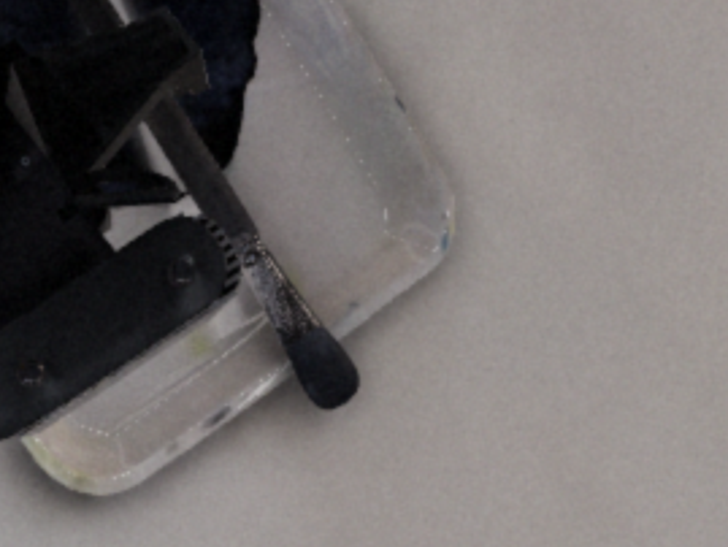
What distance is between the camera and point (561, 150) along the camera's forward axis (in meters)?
0.94

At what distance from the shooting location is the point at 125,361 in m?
0.62

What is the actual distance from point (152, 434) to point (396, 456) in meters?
0.10

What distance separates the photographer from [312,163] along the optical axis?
88.2 centimetres

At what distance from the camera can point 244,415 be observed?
0.85 m

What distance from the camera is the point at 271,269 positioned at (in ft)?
2.76

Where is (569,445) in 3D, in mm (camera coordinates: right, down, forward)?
(75, 62, 910)

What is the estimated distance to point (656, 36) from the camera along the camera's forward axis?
0.98 meters

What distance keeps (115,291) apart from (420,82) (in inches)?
12.25

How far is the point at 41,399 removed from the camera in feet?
2.03

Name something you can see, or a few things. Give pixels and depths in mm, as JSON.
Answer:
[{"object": "dark paint brush", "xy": [223, 207], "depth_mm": 836}]

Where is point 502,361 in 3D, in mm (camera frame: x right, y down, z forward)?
(50, 32, 904)

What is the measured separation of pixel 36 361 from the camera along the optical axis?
620mm
